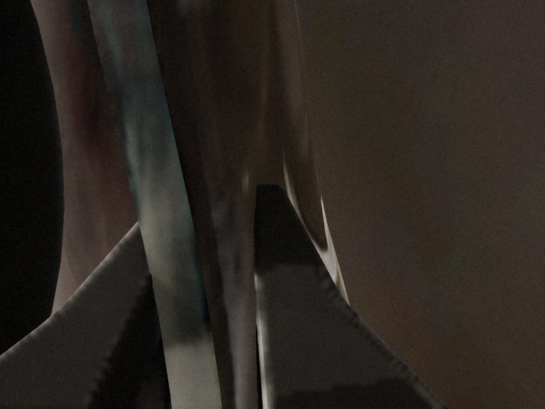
(1) From the spot at pixel 186,114, how far is the spot at pixel 138,84, in centimetres?
Solution: 0.6 cm
(2) For my depth test, please say which of the spot at pixel 151,37 and the spot at pixel 282,113 is the farther object.
Solution: The spot at pixel 282,113
(3) how far away is the spot at pixel 138,283 from the camera in this shot
Use centimetres.
Solution: 8.5 cm
(4) Looking at this photo, what's the depth of the spot at pixel 138,84, in centimetres?
Solution: 7.9 cm
(5) Could you work out the distance between the spot at pixel 151,37 and the spot at pixel 179,207, in centimetres?
Solution: 1.6 cm
(6) How far away does the spot at pixel 137,172 sit from the point where this was shot, in centimetres?
Solution: 8.4 cm
(7) At what distance from the camera does the spot at pixel 186,114 appear, in centimetres?
Solution: 8.2 cm
(8) Any idea how far the spot at pixel 282,113 is from the spot at pixel 138,283, in centimetres?
Solution: 5.6 cm
